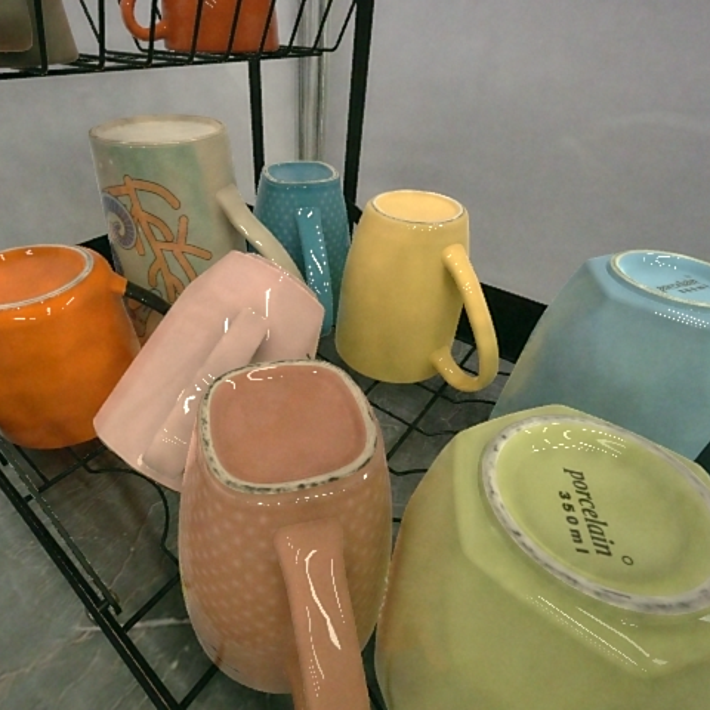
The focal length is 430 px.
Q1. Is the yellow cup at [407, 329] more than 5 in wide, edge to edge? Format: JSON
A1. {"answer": false}

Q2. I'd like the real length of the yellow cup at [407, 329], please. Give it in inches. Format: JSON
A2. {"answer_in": 4.6}

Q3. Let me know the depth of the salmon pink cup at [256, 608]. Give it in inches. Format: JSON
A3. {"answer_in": 4.7}

